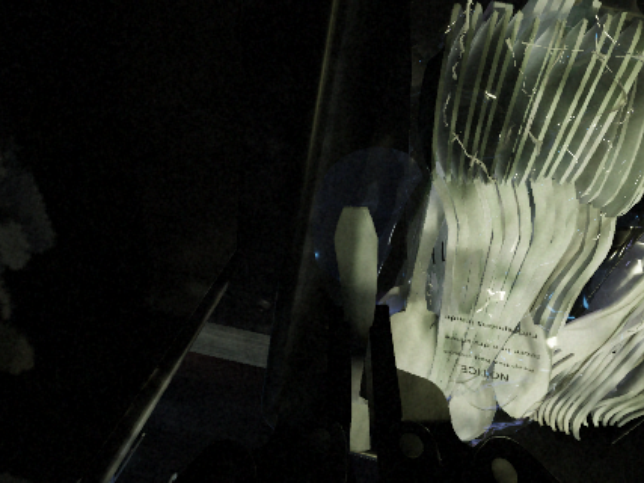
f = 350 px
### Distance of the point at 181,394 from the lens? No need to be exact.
approx. 181 cm

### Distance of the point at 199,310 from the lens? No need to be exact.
approx. 18 cm

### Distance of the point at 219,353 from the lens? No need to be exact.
approx. 158 cm

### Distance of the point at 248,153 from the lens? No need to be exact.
approx. 18 cm

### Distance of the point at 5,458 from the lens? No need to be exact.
approx. 8 cm

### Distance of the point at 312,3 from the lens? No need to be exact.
approx. 14 cm

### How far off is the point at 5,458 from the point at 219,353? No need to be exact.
approx. 161 cm

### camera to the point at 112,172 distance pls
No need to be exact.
approx. 9 cm

